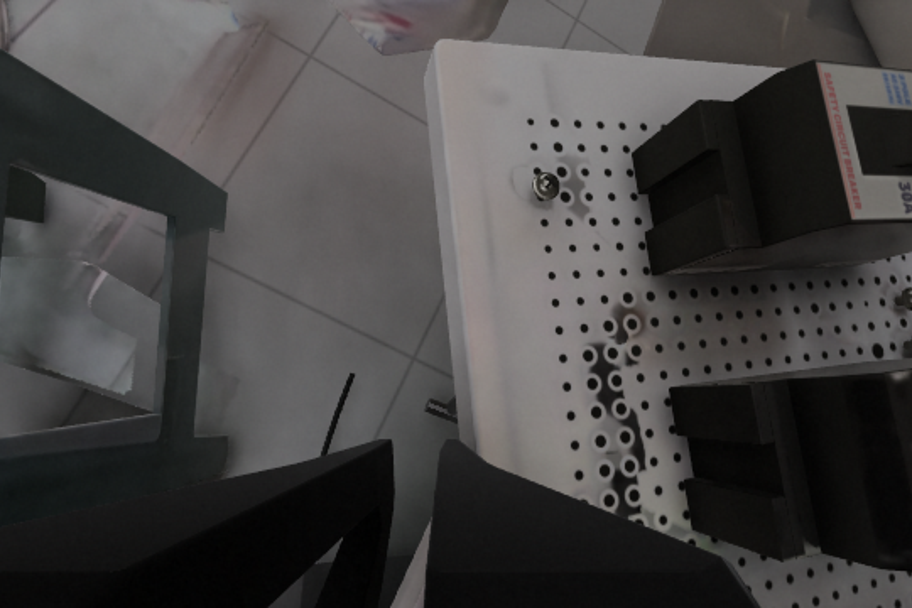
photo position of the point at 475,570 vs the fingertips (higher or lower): lower
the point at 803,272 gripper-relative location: right: 95 mm, up: 35 mm, forward: 35 mm
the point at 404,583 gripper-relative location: left: 5 mm, down: 34 mm, forward: 9 mm
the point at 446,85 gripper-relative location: right: 5 mm, up: 78 mm, forward: 25 mm
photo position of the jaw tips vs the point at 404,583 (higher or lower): higher
